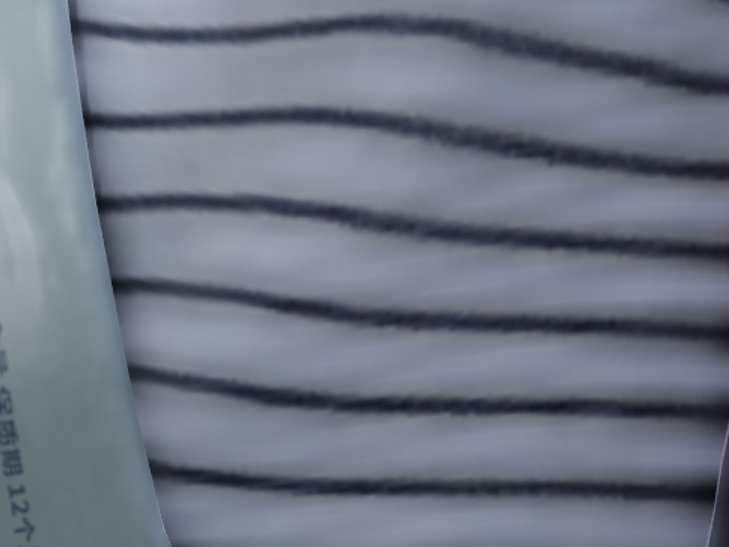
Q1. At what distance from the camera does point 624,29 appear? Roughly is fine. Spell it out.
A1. Fifteen centimetres

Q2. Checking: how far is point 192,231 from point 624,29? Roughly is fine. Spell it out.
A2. Five centimetres

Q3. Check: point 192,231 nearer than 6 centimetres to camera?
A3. No

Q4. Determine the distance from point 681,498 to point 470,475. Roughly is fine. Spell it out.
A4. Three centimetres

